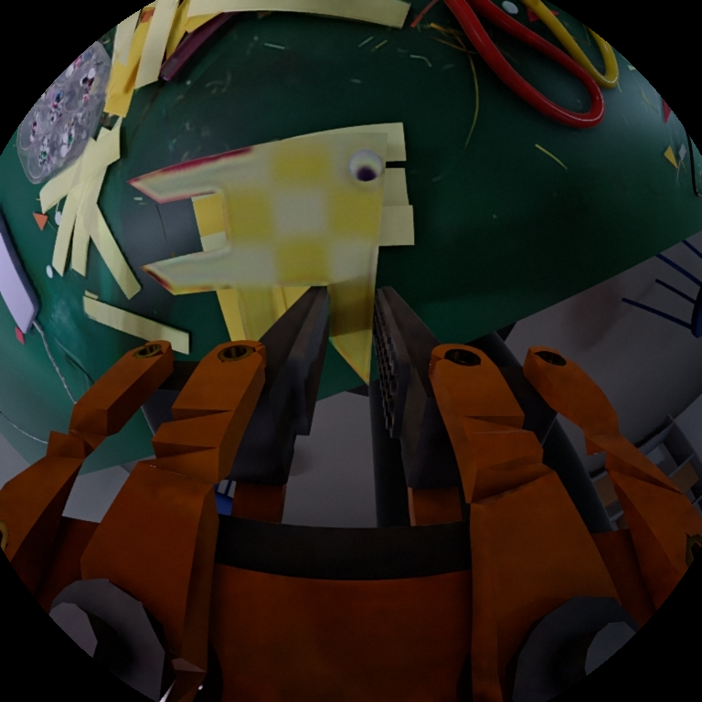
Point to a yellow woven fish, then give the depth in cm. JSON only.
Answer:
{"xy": [325, 215], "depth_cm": 8.7}

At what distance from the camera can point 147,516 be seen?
0.015 metres

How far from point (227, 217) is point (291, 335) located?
6.0 cm

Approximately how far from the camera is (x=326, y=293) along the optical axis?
99 mm

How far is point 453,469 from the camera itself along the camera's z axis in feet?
0.150

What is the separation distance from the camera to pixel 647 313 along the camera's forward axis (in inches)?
35.97

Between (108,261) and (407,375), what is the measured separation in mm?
193

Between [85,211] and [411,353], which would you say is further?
[85,211]

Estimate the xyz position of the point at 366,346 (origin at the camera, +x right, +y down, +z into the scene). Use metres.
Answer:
(0.006, -0.002, 0.117)

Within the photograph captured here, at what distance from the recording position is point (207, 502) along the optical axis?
18 millimetres

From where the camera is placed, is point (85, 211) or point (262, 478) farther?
point (85, 211)

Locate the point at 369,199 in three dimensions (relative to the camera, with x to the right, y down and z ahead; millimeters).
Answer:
(6, -52, 84)

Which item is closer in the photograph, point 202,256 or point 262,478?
point 262,478

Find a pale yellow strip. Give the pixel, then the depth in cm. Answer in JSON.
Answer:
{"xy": [166, 332], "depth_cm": 15.4}

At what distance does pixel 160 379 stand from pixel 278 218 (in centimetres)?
7.0

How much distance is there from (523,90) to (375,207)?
10.4cm

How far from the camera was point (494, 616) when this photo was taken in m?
0.010

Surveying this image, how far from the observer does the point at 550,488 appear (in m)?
0.018

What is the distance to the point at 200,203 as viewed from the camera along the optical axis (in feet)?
0.366
